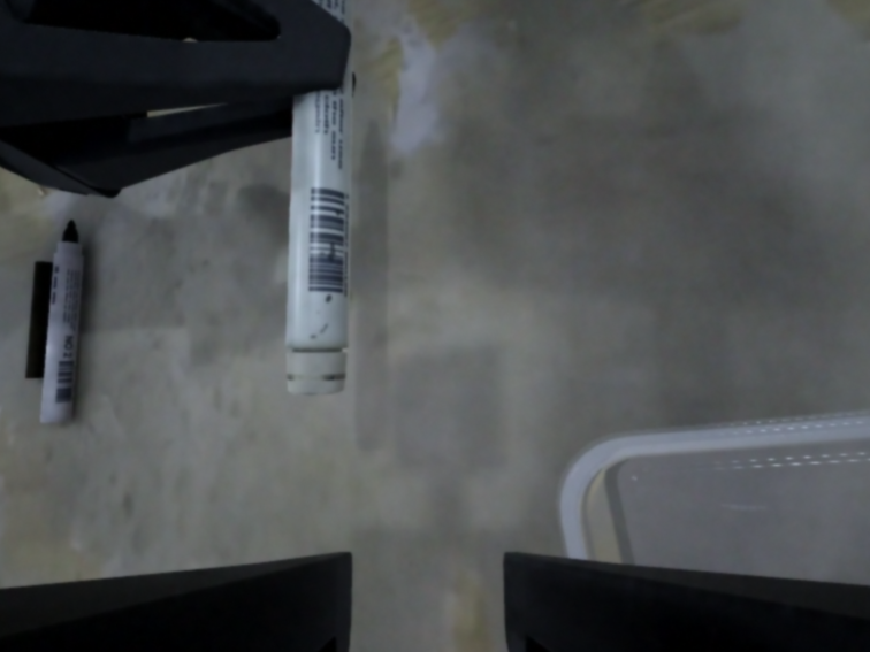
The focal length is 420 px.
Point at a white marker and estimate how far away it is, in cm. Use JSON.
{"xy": [58, 355], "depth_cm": 24.9}
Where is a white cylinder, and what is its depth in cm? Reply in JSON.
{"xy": [304, 371], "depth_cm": 9.3}
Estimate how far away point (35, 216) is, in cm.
29.0
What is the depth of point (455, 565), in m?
0.170
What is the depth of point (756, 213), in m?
0.146
